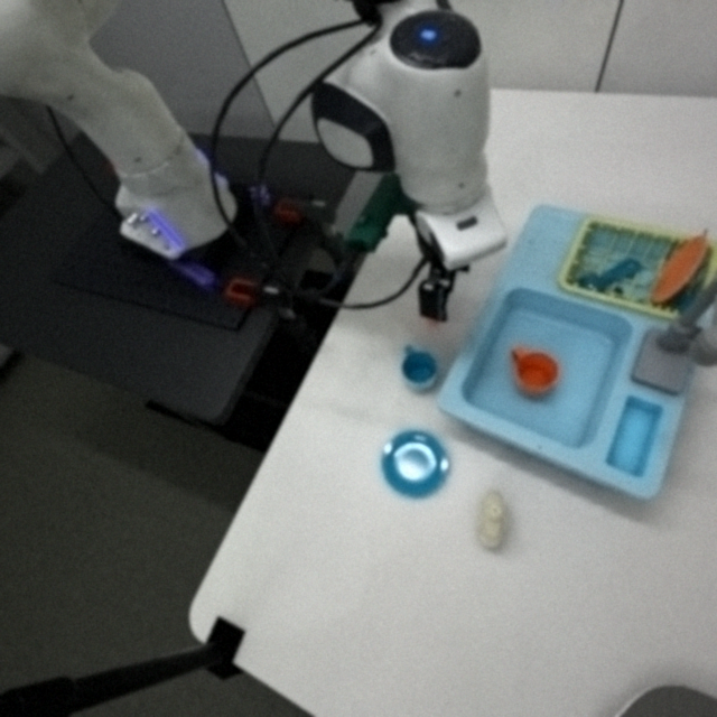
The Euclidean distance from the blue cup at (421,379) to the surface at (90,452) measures 1.407 metres.
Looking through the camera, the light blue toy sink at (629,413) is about 0.546 metres away.
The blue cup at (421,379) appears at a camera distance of 0.689 metres.
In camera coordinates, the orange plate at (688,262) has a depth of 0.566 metres.
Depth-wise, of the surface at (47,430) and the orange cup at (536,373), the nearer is the orange cup at (536,373).
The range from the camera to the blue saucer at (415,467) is 0.627 metres.
